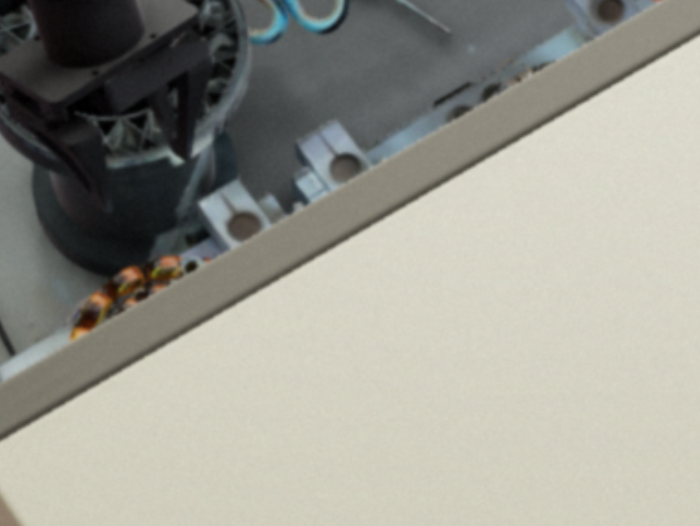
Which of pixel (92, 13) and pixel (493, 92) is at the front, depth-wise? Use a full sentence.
Between pixel (92, 13) and pixel (493, 92), the one that comes first in depth is pixel (92, 13).
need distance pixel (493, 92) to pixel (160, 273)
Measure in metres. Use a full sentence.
Measured in 3D, the distance from pixel (493, 92) to pixel (160, 273) is 0.3 m.
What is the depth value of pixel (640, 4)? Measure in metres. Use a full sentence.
The estimated depth of pixel (640, 4) from the camera is 2.7 m.
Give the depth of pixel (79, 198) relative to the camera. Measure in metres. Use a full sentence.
From the lens, pixel (79, 198) is about 2.7 m away.
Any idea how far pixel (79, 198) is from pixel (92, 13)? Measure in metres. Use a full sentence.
A straight line from pixel (79, 198) to pixel (92, 13) would be 0.3 m long.
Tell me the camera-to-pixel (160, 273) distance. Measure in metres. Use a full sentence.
Pixel (160, 273) is at a depth of 2.6 m.
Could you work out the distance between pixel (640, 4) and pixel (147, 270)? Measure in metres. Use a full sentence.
Measured in 3D, the distance from pixel (640, 4) to pixel (147, 270) is 0.4 m.
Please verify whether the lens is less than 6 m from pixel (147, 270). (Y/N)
Y
